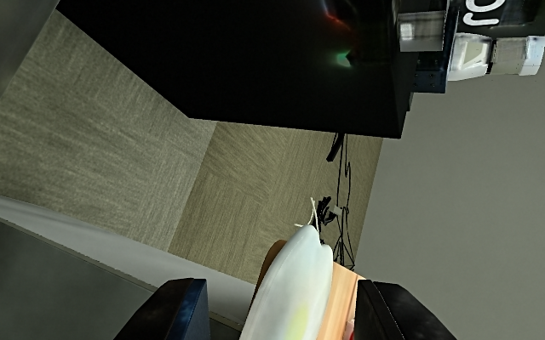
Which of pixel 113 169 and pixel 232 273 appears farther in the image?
pixel 232 273

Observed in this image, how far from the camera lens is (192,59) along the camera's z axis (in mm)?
557

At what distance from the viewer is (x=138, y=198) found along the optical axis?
74.7 cm

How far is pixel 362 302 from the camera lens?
3.37 inches

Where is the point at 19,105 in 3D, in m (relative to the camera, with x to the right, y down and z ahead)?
(-0.400, -0.102, 0.516)

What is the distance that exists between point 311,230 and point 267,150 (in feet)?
3.712

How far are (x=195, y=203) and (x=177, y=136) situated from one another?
207 mm

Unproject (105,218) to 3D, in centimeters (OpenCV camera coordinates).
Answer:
(-34.8, 10.0, 68.0)

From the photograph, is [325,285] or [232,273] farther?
[232,273]

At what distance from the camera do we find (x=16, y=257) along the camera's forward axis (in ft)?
0.685

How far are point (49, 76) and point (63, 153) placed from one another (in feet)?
0.439

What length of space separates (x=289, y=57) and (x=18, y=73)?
0.423 metres

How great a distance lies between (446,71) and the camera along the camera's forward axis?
1137 millimetres

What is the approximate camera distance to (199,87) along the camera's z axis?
65.6cm

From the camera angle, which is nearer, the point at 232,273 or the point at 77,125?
the point at 77,125

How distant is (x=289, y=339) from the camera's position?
0.367 ft

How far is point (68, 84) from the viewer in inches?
22.69
